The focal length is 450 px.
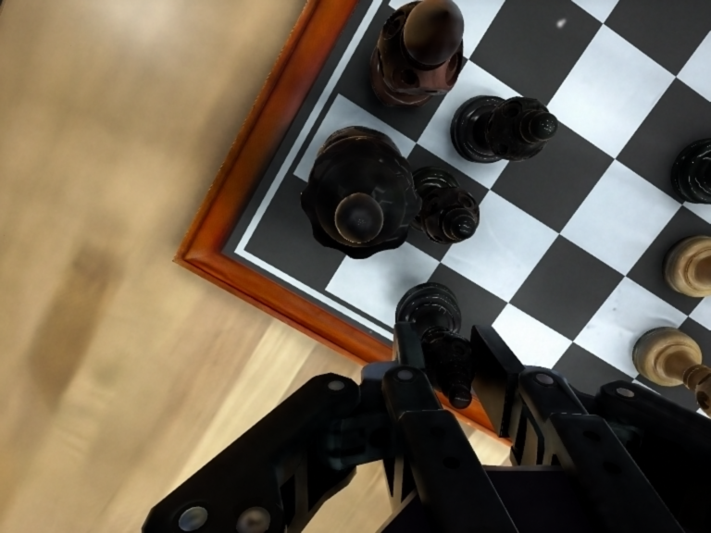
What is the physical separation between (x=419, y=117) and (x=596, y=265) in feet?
0.355

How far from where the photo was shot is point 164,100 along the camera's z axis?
21.2cm

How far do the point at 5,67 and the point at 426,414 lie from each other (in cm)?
24.3

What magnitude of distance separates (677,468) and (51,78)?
276 mm

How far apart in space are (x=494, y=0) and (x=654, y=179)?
0.345ft

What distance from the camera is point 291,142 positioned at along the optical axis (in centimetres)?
19.8

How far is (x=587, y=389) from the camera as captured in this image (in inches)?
9.05

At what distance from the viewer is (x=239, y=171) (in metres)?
0.203

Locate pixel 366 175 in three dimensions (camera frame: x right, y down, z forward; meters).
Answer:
(0.002, -0.019, 0.096)

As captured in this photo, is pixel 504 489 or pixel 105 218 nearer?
pixel 504 489

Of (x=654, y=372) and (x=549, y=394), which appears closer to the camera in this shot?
(x=549, y=394)

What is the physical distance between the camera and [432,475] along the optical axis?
0.078 meters

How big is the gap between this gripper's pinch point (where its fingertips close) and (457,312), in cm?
2.8

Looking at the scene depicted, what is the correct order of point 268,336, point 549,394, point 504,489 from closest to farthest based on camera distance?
1. point 504,489
2. point 549,394
3. point 268,336

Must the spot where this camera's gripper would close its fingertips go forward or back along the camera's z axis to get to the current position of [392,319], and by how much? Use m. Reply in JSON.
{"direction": "forward", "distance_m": 0.054}

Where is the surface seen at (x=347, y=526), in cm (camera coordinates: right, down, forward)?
(-0.5, 16.0, 27.8)

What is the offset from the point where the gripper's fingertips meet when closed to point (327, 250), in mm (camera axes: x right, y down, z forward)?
(-45, -37, 45)

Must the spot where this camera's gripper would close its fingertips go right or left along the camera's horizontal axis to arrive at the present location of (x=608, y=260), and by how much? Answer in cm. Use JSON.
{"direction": "right", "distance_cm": 8.7}

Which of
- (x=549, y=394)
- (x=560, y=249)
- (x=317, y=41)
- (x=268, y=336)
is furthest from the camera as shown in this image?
(x=268, y=336)

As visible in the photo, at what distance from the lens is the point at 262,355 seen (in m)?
0.247

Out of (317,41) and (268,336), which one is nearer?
(317,41)

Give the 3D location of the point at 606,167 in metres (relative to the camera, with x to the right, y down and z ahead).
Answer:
(0.112, -0.044, 0.200)

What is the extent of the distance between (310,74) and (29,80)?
134 millimetres

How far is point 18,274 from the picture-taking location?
235 millimetres

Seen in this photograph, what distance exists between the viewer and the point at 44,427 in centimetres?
25.9

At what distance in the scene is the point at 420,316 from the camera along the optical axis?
186mm

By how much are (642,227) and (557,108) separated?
0.224 feet
